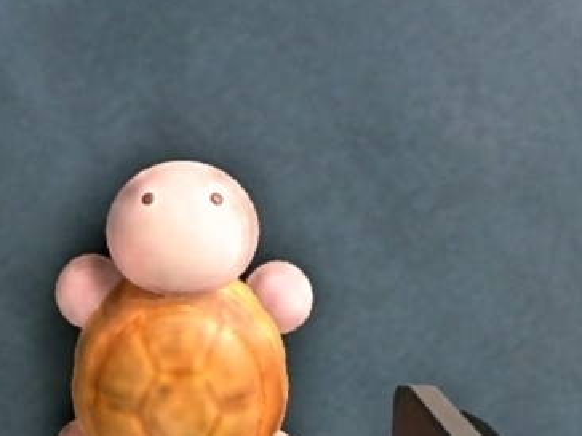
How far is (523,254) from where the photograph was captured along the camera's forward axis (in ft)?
0.59

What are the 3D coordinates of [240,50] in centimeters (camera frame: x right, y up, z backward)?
(-1.2, 3.8, -16.3)

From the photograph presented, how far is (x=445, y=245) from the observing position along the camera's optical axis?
178 millimetres

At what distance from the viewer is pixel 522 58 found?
17.3 cm

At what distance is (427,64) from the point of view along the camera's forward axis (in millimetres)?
170

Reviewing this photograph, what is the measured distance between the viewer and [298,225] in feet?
0.56

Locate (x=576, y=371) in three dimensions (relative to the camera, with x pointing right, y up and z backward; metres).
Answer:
(0.068, -0.037, -0.189)

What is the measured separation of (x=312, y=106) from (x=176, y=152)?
0.03 meters

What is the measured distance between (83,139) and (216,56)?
0.04 m

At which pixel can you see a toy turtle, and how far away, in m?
(187, 368), 0.145 m

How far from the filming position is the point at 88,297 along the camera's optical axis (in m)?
0.15

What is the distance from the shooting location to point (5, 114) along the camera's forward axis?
0.16 m

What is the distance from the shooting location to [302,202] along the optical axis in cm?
17.1
